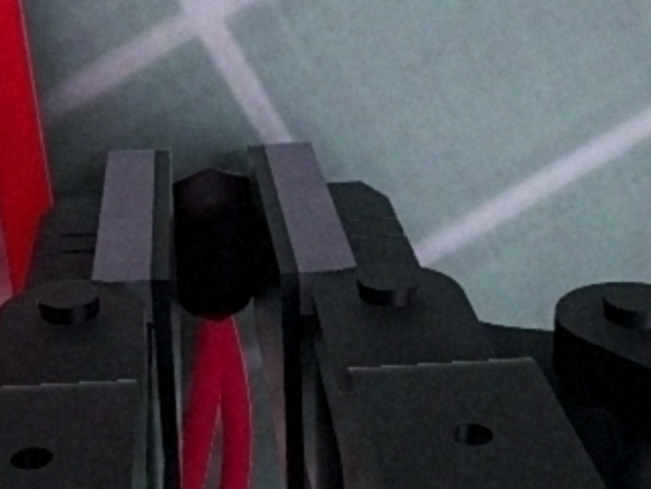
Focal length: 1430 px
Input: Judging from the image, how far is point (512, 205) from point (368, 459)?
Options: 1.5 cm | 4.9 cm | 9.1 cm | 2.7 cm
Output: 9.1 cm
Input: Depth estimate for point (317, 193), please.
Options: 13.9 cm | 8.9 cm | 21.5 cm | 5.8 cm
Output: 13.9 cm
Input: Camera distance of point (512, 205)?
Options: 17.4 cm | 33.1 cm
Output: 17.4 cm
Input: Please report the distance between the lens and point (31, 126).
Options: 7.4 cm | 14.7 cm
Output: 14.7 cm
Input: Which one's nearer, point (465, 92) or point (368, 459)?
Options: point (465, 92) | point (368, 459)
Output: point (368, 459)
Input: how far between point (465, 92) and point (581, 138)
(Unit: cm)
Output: 1.6 cm
